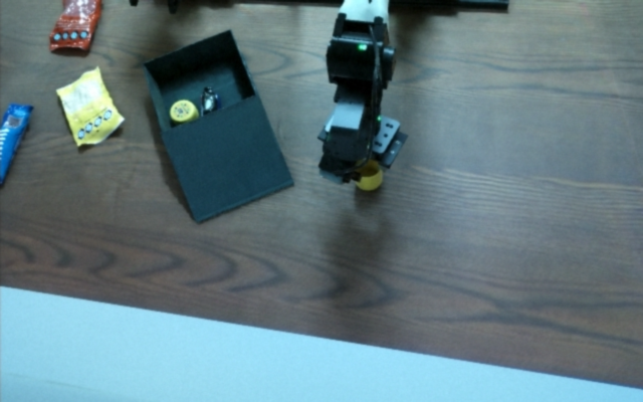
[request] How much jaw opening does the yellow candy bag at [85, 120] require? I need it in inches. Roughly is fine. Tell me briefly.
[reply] Something like 4 in.
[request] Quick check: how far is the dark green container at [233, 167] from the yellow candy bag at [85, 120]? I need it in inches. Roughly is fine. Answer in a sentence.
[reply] I get 14 in.
